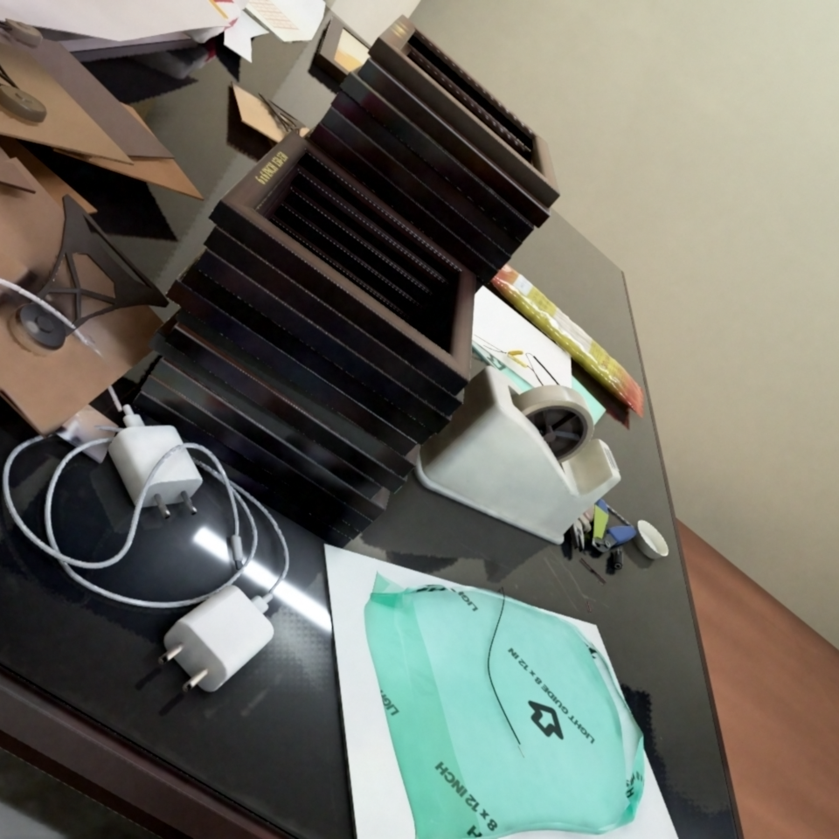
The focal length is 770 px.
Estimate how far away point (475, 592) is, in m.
0.65
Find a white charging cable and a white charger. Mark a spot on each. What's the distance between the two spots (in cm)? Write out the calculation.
White charging cable: at (242, 567), depth ≈ 49.2 cm
White charger: at (220, 620), depth ≈ 43.0 cm
Offset across the image ≈ 1.8 cm
Depth offset = 49.2 - 43.0 = 6.2 cm
Distance = sqrt(offset across the image^2 + depth offset^2) = sqrt(1.8^2 + 6.2^2) = 6.5 cm
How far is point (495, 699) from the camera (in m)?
0.57
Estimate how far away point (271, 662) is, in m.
0.47
